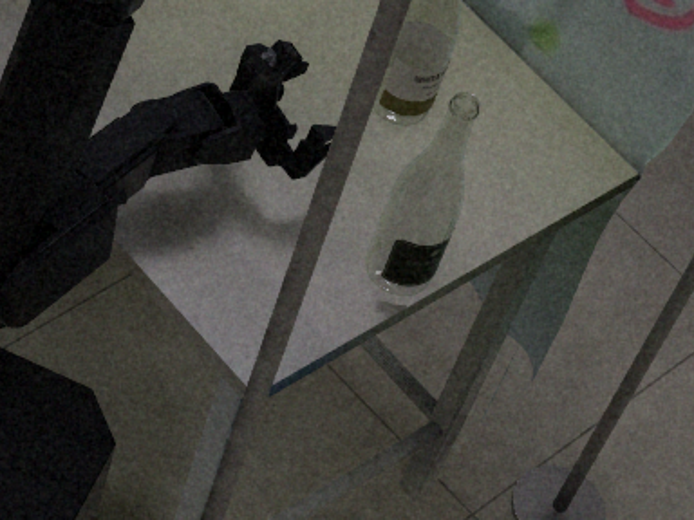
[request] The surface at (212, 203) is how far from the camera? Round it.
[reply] around 2.6m
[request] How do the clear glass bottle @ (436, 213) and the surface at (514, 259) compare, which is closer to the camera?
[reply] the clear glass bottle @ (436, 213)
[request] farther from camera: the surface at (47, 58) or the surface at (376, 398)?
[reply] the surface at (376, 398)
